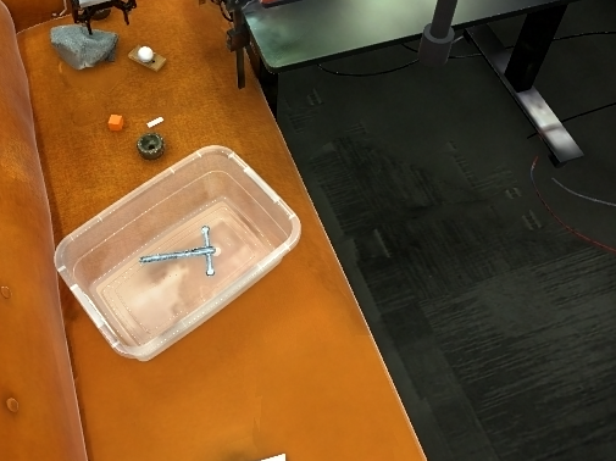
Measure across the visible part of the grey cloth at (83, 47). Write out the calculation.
True size ≈ 15.2 cm
Opposite edges: (51, 41), (114, 54)
Apparent size = √((114 − 51)² + (54 − 41)²) = 64 px
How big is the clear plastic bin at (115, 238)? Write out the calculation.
True size ≈ 40.6 cm
Opposite edges: (87, 313), (268, 184)
Apparent size = √((268 − 87)² + (313 − 184)²) = 222 px
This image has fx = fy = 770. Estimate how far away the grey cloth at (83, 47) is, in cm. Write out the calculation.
Depth = focal length × true size / apparent size = 770 × 15.2 / 64 = 182.9 cm
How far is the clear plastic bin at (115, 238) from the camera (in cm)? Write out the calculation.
Depth = focal length × true size / apparent size = 770 × 40.6 / 222 = 140.8 cm
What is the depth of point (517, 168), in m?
2.19
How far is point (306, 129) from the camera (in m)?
2.29
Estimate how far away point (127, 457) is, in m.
1.32
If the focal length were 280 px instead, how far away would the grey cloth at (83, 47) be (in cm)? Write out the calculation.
Depth = focal length × true size / apparent size = 280 × 15.2 / 64 = 66.5 cm
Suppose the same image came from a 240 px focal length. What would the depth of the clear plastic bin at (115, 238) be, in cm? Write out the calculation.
Depth = focal length × true size / apparent size = 240 × 40.6 / 222 = 43.9 cm
